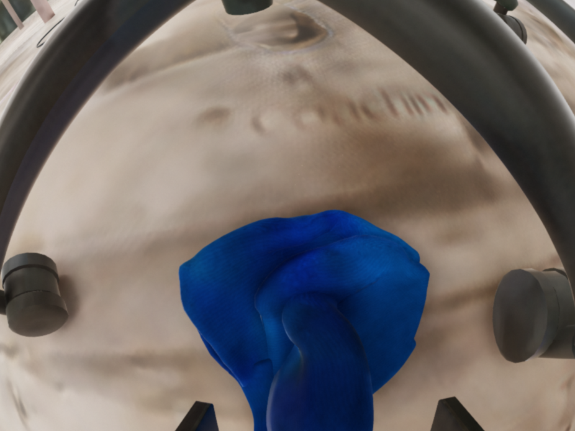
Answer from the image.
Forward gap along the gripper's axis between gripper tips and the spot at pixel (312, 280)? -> Close to 24 millimeters.
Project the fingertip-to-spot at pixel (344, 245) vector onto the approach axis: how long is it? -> About 37 millimeters.
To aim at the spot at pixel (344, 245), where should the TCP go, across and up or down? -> Move 10 millimeters right and 66 millimeters up.
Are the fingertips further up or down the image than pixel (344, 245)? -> The fingertips are further down in the image.
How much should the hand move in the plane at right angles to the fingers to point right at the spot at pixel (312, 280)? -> Needs 6 millimeters left and 52 millimeters up to point at the spot at pixel (312, 280).
